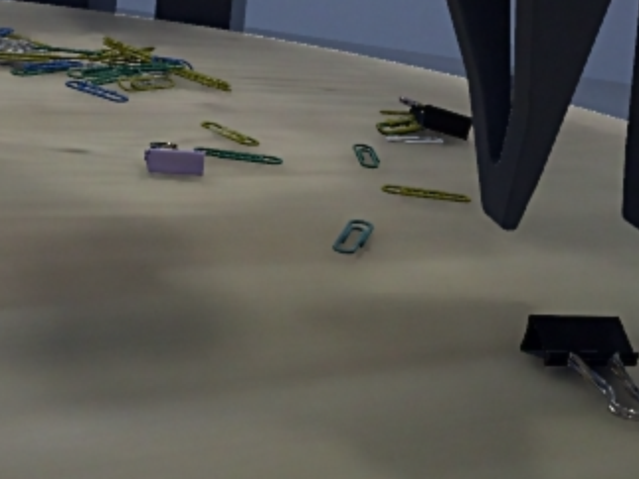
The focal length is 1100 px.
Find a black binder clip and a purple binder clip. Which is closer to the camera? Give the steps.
Black binder clip: pixel (434, 117), depth ≈ 48.3 cm
Purple binder clip: pixel (194, 165), depth ≈ 38.1 cm
Comparison: 38.1 < 48.3
Answer: purple binder clip
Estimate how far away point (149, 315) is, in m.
0.269
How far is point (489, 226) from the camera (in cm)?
38.0
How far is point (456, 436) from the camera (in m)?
0.234
